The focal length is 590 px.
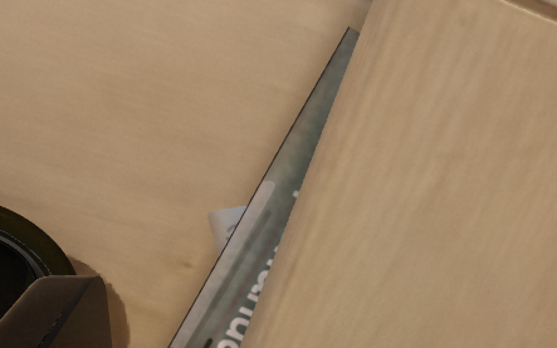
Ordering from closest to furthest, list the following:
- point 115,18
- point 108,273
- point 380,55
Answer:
point 380,55
point 115,18
point 108,273

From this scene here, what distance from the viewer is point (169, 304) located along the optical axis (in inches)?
8.92

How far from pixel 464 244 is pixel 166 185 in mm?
104

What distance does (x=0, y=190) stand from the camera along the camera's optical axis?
20.7 centimetres

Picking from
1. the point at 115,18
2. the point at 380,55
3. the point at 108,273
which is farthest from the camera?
the point at 108,273

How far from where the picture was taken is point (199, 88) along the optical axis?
0.20 meters

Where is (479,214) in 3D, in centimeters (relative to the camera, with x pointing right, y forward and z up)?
(6.4, 18.7, -1.3)

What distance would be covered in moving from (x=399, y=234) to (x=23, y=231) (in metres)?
0.11

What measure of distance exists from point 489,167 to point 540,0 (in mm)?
51

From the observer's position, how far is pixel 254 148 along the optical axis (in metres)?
0.21

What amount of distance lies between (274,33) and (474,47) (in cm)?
6.6

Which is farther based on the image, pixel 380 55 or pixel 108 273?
pixel 108 273

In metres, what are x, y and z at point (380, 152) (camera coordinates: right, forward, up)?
(0.031, 0.177, 0.006)

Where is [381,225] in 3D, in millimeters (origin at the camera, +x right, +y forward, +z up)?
(32, 185, -16)

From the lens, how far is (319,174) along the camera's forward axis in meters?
0.18

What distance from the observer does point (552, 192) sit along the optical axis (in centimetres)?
18.7

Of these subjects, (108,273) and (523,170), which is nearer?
(523,170)

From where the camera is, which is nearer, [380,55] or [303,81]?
[380,55]

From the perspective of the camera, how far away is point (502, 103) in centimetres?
17.6

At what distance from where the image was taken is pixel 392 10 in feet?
0.54

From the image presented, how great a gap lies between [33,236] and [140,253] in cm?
5.6

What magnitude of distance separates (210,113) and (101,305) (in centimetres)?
14.1

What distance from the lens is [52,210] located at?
0.693 ft
